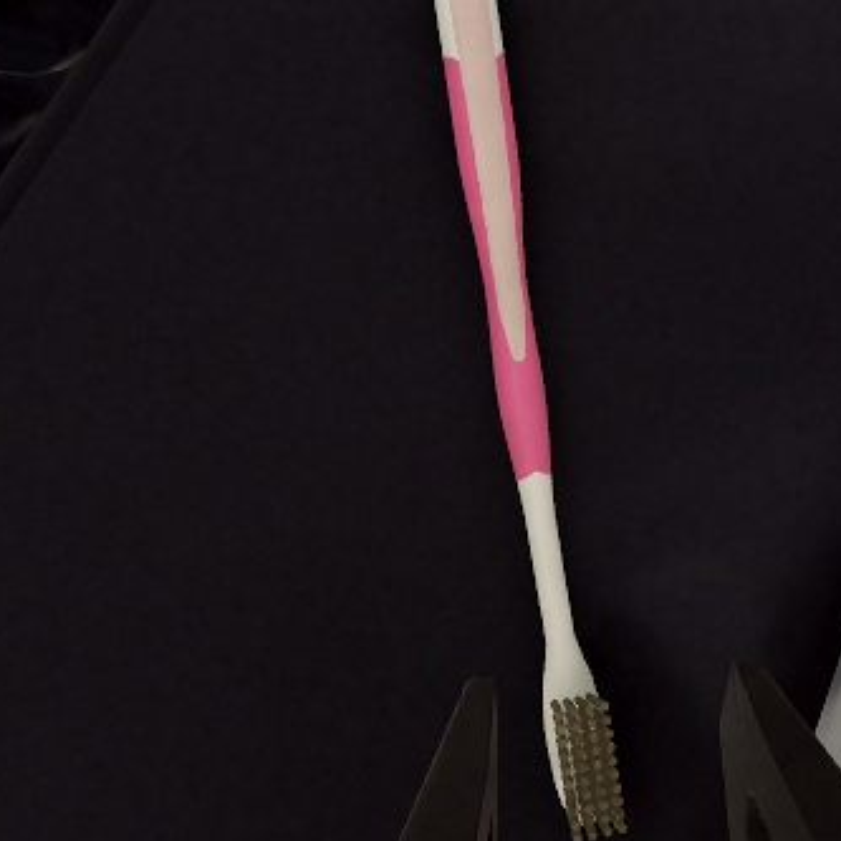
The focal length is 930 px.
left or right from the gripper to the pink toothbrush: Left.
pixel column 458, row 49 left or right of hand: Left.
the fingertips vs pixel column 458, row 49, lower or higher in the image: Lower.
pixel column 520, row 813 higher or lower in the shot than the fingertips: Lower.
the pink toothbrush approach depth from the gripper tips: 6.7 centimetres.
